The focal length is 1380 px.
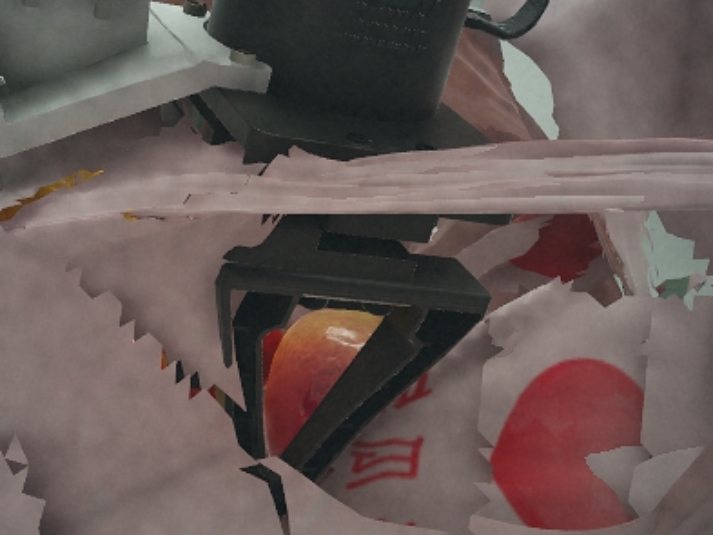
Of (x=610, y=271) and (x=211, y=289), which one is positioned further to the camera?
(x=610, y=271)

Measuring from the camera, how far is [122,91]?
285 millimetres

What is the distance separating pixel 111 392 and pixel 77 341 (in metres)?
0.014

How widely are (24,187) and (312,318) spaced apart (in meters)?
0.144

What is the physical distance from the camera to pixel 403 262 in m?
0.293

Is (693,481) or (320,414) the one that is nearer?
(693,481)

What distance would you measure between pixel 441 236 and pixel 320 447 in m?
0.155

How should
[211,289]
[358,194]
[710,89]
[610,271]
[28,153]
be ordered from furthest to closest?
[710,89] → [610,271] → [28,153] → [211,289] → [358,194]

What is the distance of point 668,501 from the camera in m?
0.262

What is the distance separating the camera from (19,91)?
29.7cm

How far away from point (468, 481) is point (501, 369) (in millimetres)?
29

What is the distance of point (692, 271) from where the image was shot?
0.542 m

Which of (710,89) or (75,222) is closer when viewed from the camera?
(75,222)

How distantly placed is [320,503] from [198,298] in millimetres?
51

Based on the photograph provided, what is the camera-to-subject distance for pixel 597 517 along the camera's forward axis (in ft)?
1.097

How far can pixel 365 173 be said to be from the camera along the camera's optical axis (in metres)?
0.245

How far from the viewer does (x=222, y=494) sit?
29.7 centimetres

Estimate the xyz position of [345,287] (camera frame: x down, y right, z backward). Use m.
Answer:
(0.004, -0.002, -0.288)

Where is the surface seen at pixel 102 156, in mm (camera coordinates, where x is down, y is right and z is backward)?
(-25, -56, -305)

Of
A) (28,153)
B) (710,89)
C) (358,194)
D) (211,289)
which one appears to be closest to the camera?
(358,194)

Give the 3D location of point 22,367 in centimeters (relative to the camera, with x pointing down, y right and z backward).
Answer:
(2.1, -7.1, -29.2)

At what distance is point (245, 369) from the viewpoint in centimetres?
30.5
